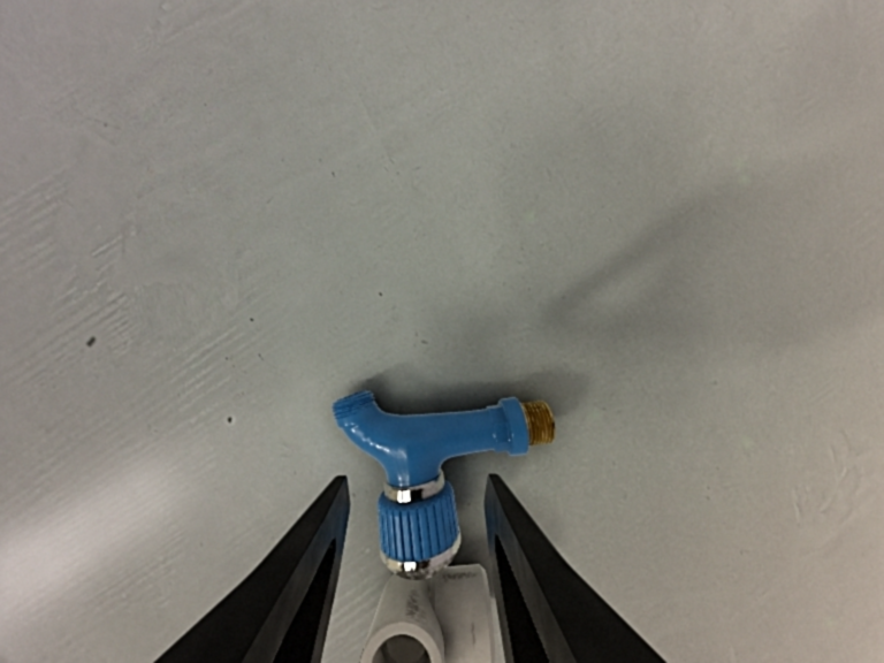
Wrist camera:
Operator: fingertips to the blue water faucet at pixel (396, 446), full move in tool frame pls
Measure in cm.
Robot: 1.2 cm to the left, 2.1 cm down, 3.9 cm forward
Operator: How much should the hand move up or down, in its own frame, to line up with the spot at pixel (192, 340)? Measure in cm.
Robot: 1.3 cm up
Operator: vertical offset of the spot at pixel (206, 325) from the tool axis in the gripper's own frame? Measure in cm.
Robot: 2.0 cm up
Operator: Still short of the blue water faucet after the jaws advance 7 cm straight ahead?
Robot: nope
